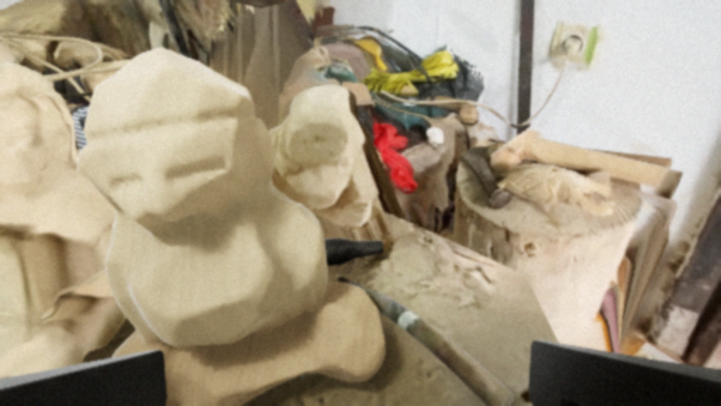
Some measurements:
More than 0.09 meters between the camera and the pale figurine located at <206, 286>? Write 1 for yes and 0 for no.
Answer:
1
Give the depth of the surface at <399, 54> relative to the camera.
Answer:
Roughly 0.924 meters
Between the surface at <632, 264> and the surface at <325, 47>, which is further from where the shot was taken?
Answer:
The surface at <325, 47>
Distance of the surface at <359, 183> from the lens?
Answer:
Roughly 0.349 meters
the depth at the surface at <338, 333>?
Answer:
Roughly 0.206 meters
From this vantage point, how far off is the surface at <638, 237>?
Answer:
Roughly 0.604 meters
